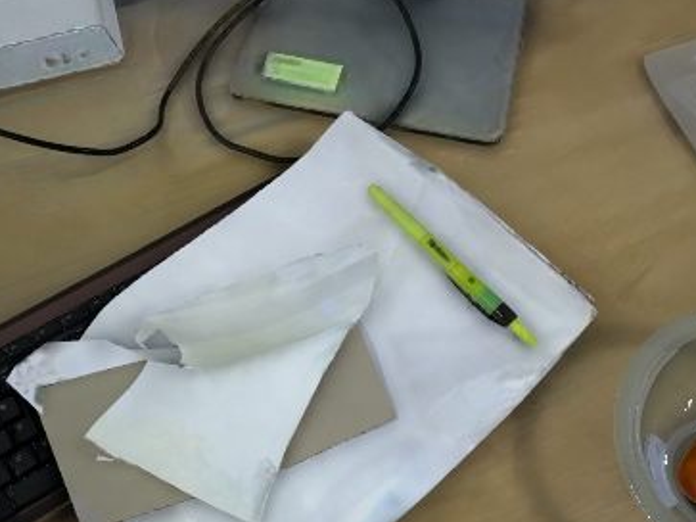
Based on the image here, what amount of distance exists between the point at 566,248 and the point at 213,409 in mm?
298

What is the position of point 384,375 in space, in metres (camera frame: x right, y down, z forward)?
(0.024, 0.076, 0.558)

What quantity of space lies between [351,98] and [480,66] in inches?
4.51

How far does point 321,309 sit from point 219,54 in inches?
12.46

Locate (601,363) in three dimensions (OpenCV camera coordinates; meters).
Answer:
(0.177, 0.072, 0.602)

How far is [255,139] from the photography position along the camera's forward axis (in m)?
0.689

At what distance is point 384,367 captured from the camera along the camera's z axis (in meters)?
0.561

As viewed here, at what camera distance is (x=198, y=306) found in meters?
0.477

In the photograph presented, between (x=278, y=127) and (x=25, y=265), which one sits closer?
(x=25, y=265)

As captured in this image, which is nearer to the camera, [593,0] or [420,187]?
[420,187]

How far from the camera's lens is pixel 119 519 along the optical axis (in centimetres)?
50.6

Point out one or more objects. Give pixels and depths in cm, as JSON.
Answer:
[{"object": "yellow-green pen", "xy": [430, 240], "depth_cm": 57.6}, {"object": "white packaging", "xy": [326, 208], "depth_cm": 59.5}, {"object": "crumpled white sheet", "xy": [183, 407], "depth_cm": 52.4}]

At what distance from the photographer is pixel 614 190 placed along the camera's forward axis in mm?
669

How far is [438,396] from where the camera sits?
55.2 centimetres

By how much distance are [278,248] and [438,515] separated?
0.209 m

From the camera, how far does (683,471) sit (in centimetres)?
52.9

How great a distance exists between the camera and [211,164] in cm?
67.7

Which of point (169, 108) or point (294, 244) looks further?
point (169, 108)
